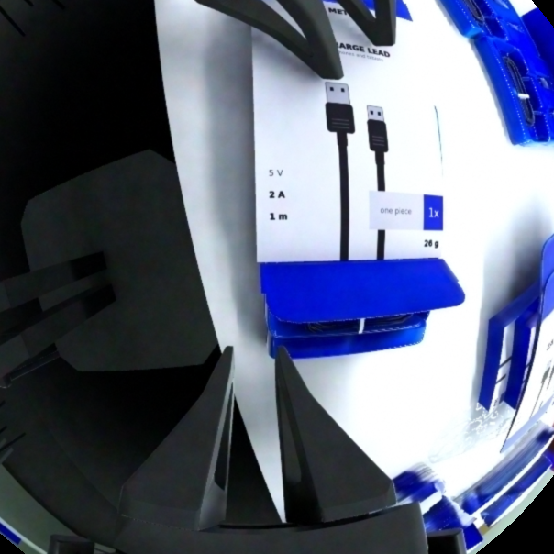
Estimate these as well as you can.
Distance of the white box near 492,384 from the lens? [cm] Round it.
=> Roughly 17 centimeters
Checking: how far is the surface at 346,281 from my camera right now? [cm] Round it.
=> Roughly 11 centimeters
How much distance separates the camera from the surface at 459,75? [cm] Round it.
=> Roughly 12 centimeters
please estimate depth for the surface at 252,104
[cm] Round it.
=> Roughly 12 centimeters
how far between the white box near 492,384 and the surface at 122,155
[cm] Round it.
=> Roughly 110 centimeters
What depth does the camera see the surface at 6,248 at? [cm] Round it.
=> Roughly 77 centimeters
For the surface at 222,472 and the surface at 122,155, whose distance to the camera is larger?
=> The surface at 122,155
